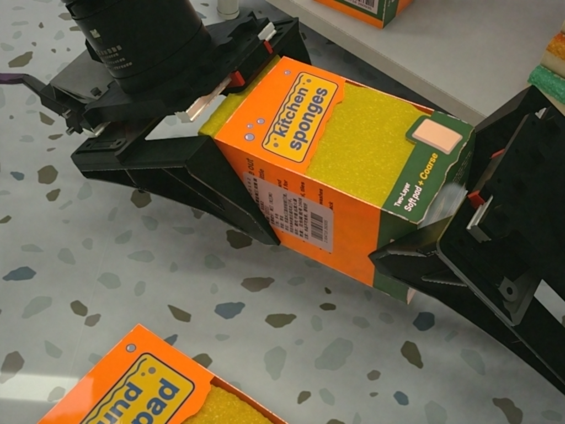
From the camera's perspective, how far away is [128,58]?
0.397m

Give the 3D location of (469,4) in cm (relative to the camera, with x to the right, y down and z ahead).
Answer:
(14.5, -16.1, 60.5)

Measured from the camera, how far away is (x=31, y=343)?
461mm

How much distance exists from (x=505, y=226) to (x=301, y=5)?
33.0 cm

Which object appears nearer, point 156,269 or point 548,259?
point 548,259

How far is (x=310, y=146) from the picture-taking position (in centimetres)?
38.5

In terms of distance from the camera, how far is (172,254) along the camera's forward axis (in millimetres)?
510

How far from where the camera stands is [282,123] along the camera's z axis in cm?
39.5

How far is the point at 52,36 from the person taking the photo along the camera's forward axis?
0.665 meters

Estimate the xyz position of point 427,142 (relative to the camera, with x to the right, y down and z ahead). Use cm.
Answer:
(7.2, -3.4, 38.5)

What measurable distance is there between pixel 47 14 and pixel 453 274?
0.486 meters

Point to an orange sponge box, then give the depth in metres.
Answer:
(336, 183), 0.371 metres

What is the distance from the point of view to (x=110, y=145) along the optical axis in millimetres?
424

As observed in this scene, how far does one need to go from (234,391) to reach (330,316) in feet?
0.335

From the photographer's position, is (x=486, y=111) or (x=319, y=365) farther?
(x=486, y=111)

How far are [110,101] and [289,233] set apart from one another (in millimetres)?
121

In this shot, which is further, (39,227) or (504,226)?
(39,227)

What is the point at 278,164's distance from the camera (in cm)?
38.0
